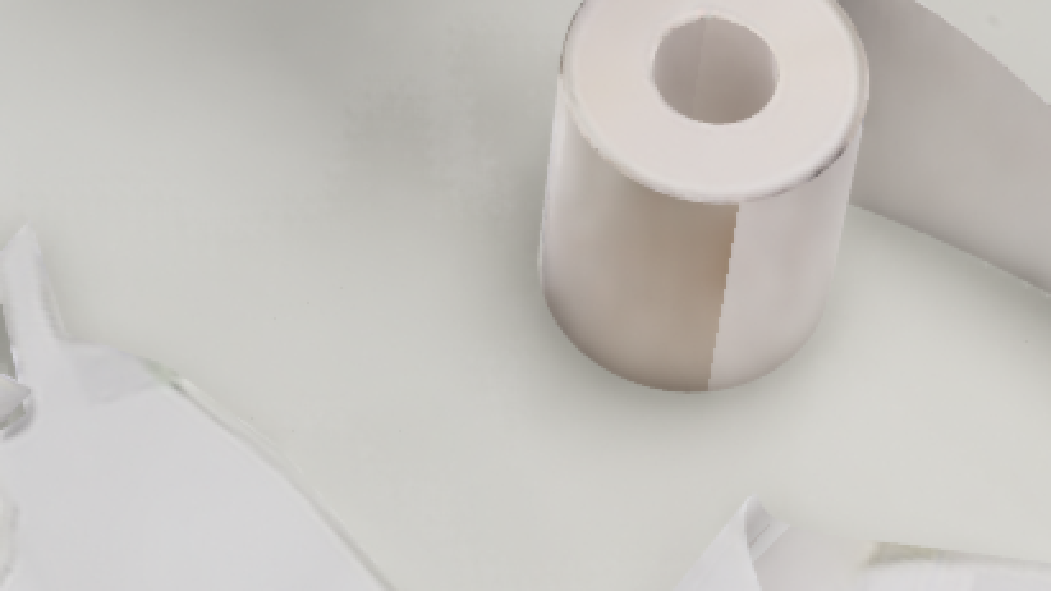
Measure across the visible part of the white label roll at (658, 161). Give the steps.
Real size: about 7.2 cm
Opposite edges: (552, 140), (848, 199)
Size in the image = sqrt((848 - 552)^2 + (199 - 140)^2) = 302 px
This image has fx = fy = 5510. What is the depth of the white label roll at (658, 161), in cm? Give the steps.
Depth = focal length * real size / size in the image = 5510 * 7.2 / 302 = 131.4 cm
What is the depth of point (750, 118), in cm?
128.8
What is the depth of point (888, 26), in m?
1.327
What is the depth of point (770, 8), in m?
1.306
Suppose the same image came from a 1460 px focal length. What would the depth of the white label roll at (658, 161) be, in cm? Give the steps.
Depth = focal length * real size / size in the image = 1460 * 7.2 / 302 = 34.8 cm
